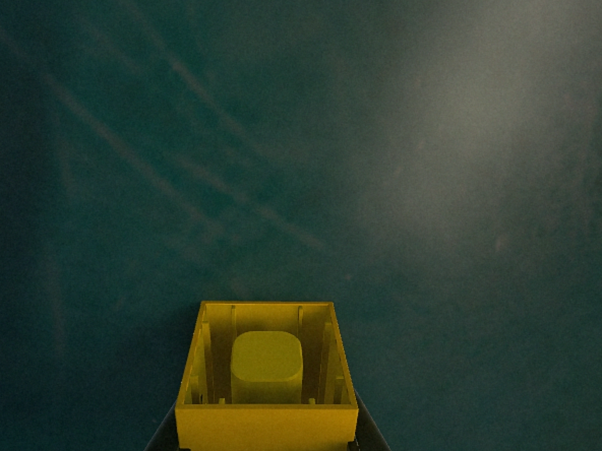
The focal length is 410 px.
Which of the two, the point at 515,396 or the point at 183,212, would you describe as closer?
the point at 183,212

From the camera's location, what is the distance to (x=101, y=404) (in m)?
0.109

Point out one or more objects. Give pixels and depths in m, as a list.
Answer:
- yellow toy brick (250, 372): 0.079 m

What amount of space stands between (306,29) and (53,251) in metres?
0.071

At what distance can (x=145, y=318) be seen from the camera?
0.097m

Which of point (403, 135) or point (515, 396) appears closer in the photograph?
point (403, 135)

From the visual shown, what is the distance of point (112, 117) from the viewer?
7.7cm

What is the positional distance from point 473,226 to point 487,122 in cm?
2.3

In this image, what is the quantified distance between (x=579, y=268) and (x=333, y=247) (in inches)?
2.33

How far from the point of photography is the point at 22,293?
9.2cm

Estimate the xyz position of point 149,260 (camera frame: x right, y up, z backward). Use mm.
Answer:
(-35, -8, -91)

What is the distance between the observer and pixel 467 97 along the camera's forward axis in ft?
0.266

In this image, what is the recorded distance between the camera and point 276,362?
82 mm

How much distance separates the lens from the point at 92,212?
84 mm

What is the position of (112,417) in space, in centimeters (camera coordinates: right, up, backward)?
(-5.4, -5.5, -11.1)

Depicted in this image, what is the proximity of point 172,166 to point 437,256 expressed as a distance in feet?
0.205

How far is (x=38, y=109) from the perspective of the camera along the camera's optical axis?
0.245ft
